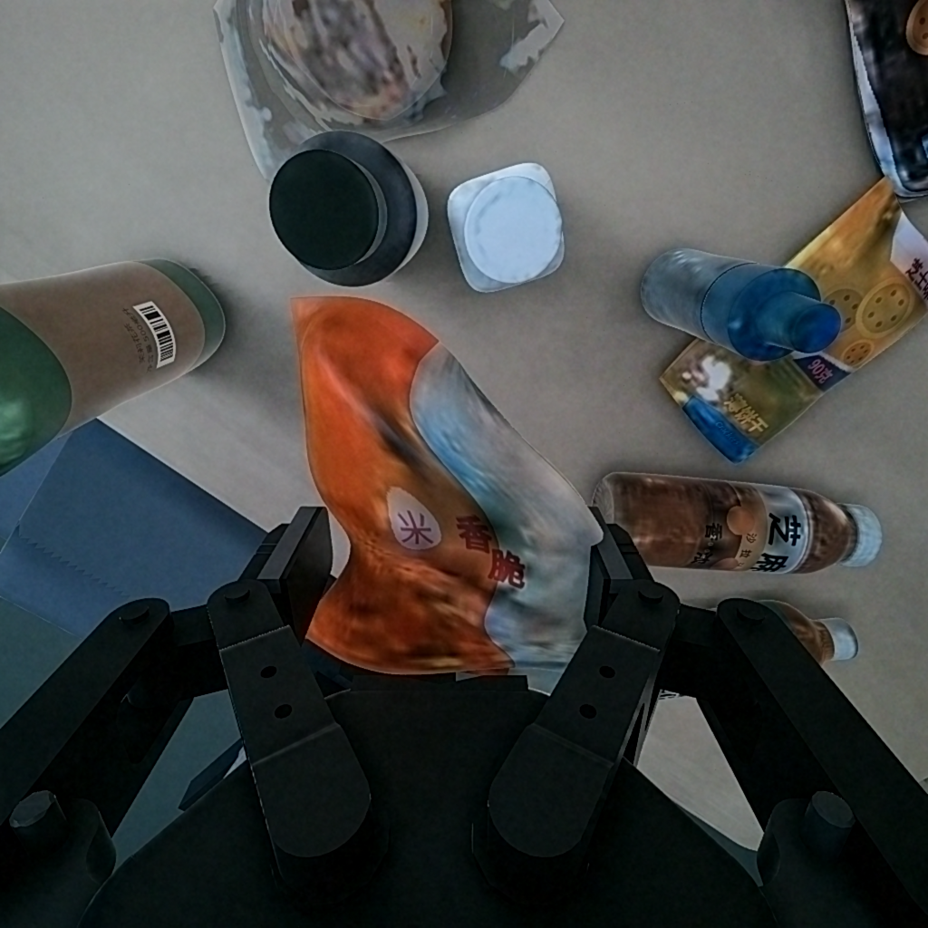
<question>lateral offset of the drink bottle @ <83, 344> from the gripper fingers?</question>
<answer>145 mm to the left</answer>
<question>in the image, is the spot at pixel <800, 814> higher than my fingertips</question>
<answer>no</answer>
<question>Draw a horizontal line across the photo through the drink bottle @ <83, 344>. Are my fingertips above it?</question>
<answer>no</answer>
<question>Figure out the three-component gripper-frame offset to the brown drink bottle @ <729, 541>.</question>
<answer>169 mm to the right, 94 mm down and 141 mm forward</answer>
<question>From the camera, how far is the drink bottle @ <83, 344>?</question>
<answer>205 mm</answer>
